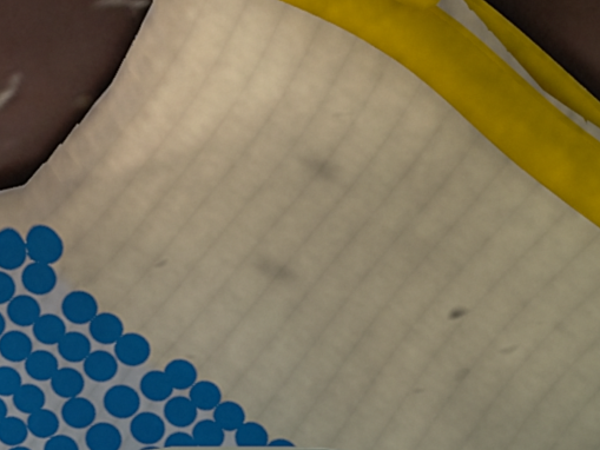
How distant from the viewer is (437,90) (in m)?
0.164

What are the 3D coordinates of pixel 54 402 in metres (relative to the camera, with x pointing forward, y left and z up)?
(0.177, 0.027, -0.020)

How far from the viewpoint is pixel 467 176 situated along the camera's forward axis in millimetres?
167

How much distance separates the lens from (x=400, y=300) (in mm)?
172

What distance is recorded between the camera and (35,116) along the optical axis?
0.175m

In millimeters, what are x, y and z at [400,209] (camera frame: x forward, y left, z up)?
(168, -10, 2)

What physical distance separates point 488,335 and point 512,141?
0.021 meters

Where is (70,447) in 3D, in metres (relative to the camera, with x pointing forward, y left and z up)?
(0.178, 0.026, -0.025)

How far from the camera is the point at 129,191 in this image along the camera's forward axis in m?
0.169

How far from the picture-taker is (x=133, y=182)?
169mm

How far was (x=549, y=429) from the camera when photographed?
0.571 ft

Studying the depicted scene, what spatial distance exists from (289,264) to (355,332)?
0.010m

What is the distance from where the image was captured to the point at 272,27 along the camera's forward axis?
0.162 meters

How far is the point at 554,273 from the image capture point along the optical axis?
0.169 m
